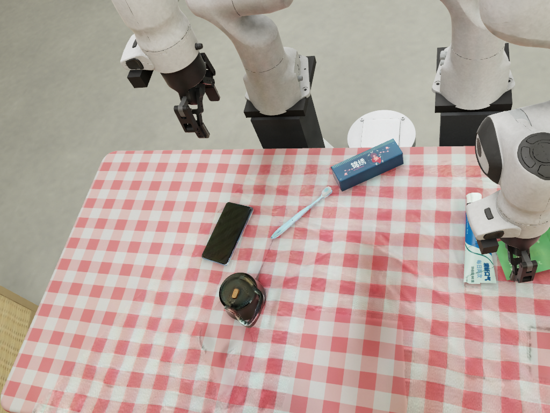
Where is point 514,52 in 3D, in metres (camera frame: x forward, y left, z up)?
(2.135, -1.066, 0.683)

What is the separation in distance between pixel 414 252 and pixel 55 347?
2.759 feet

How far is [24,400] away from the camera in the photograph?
1057 millimetres

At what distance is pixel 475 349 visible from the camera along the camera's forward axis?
2.881 ft

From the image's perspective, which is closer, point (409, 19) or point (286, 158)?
point (286, 158)

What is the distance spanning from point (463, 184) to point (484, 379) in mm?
413

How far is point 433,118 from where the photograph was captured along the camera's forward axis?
2063 mm

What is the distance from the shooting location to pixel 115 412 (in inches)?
39.00

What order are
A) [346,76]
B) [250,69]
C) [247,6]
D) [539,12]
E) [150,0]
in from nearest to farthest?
[539,12]
[150,0]
[247,6]
[250,69]
[346,76]

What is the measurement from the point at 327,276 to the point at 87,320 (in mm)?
572

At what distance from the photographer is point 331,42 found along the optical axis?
2476 mm

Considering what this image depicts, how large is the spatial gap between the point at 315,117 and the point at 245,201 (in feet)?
1.394

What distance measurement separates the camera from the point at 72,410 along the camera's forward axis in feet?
3.336

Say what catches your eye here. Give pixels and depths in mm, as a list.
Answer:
- black smartphone [226, 244]: 1124 mm
- light blue toothbrush [282, 228]: 1109 mm
- black bottle lid [245, 291]: 1002 mm
- dark blue box [370, 164]: 1096 mm

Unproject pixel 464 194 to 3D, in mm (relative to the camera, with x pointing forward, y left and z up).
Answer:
(1045, -413, 25)

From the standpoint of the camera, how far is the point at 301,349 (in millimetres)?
960

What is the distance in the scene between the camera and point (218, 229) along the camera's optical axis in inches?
45.37
